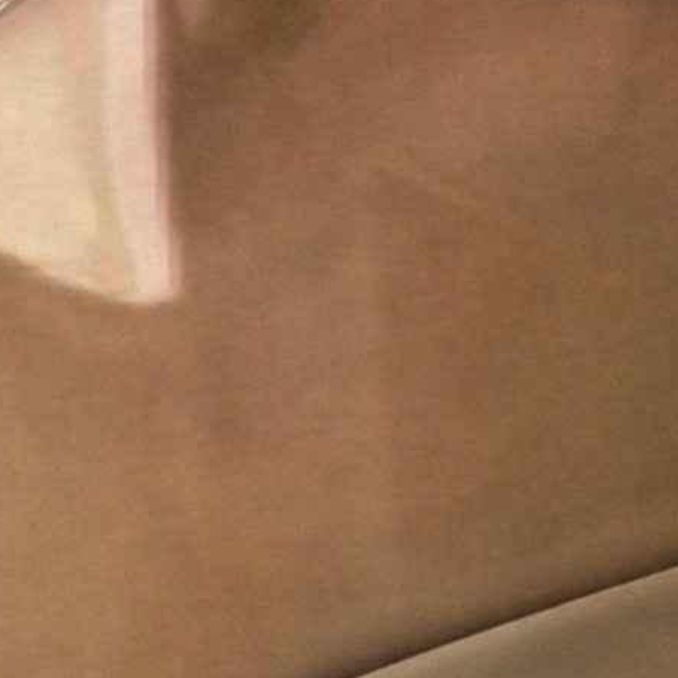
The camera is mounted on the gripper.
the spot at [398, 601] z distance from camera - 9.4 in
the spot at [269, 367] depth from viewpoint - 9.6 in
true distance the spot at [131, 659] to the spot at [276, 502] - 1.2 in
measured depth of the spot at [375, 85] - 10.1 in
distance between the spot at [527, 105] and the spot at [375, 85] - 0.9 in
distance camera to the spot at [276, 502] - 9.4 in
the spot at [651, 334] depth (from camera) - 10.0 in
the spot at [527, 105] camera distance - 10.1 in
